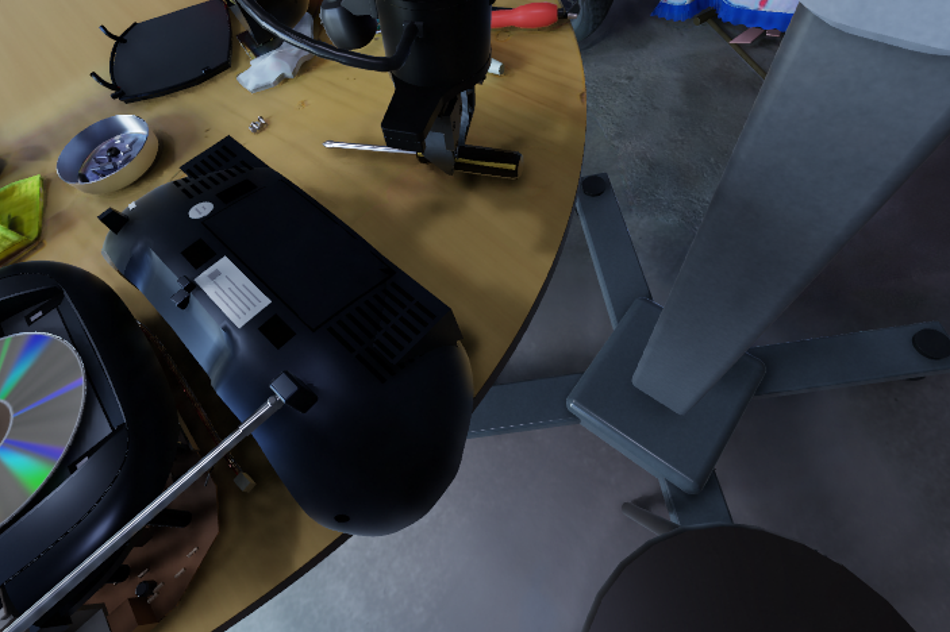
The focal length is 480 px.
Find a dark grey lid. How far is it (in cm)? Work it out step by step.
Location: (203, 43)
Opposite edges: (109, 66), (232, 35)
Size in the image = √((232 - 109)² + (66 - 35)²) = 127 px
True size ≈ 14.4 cm
Distance = focal length × true size / size in the image = 480 × 14.4 / 127 = 54.4 cm
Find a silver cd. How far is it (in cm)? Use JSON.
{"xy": [4, 388], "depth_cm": 27.5}
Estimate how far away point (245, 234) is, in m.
0.27
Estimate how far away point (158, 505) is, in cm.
19.0
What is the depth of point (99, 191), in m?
0.44
